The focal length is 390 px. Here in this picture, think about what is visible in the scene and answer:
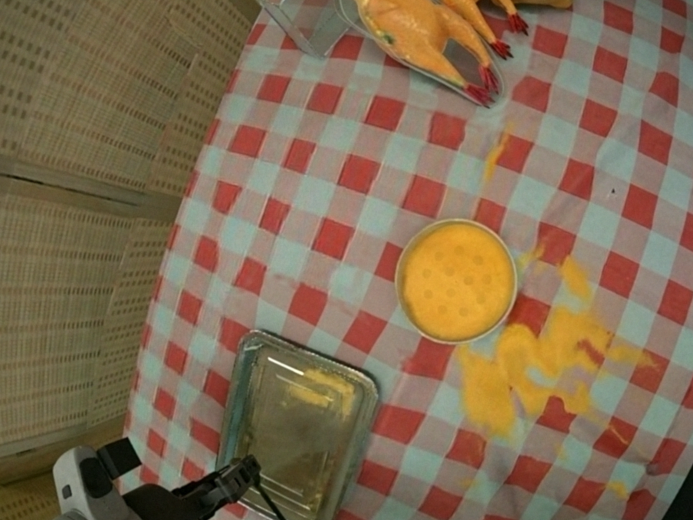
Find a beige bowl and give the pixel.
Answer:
[421, 235]

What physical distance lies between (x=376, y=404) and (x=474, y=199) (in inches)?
9.93

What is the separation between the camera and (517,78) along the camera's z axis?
38.4 centimetres

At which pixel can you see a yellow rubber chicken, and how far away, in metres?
[420,35], 0.337 metres

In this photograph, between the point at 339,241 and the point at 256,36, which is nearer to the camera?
the point at 339,241

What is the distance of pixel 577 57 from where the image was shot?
359 mm

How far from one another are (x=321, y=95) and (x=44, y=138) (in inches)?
17.16

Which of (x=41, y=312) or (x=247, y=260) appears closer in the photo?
(x=247, y=260)

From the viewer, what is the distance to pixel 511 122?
1.263 ft

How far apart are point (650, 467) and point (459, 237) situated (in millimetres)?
361

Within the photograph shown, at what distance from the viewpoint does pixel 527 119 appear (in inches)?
14.93

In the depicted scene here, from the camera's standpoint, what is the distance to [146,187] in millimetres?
685

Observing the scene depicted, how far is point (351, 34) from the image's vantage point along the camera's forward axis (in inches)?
17.99

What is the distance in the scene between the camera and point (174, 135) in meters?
0.707

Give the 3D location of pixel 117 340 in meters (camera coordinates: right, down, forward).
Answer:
(-0.536, 0.185, 0.783)

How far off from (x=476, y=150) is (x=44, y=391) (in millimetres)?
911

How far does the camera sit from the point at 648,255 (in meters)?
0.326

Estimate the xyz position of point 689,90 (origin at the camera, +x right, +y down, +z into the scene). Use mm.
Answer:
(416, -209, 306)

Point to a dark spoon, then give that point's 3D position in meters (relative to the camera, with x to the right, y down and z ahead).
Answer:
[257, 476], at (-0.102, 0.243, 0.381)
